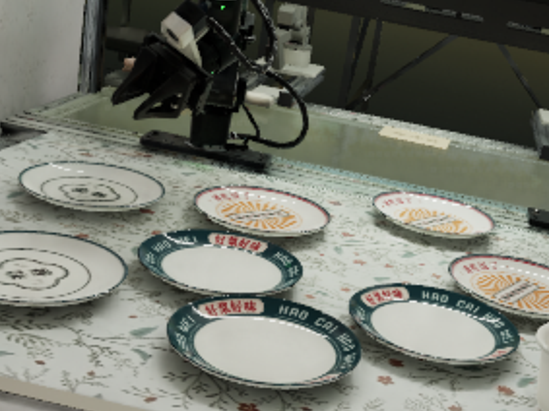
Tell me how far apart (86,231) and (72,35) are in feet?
2.296

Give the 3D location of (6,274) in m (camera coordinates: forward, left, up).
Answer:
(0.924, 0.261, -0.068)

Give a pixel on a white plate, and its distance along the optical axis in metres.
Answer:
(37, 179), 1.198 metres

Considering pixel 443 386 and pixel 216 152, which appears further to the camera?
pixel 216 152

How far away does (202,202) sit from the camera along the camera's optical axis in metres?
1.199

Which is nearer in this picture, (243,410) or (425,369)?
(243,410)

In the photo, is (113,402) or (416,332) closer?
(113,402)

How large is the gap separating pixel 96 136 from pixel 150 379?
75.8 cm

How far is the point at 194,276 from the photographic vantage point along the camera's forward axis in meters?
0.985

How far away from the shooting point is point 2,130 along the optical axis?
4.861 feet

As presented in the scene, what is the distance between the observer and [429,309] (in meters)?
0.988

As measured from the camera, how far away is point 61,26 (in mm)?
1629

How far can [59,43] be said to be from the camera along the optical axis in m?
1.635

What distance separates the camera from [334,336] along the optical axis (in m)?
0.878

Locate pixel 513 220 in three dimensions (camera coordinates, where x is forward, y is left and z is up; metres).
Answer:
(1.392, -0.368, -0.022)

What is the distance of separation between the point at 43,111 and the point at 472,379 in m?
0.965

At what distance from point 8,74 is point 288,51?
0.829m

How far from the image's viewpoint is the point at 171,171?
4.446 feet
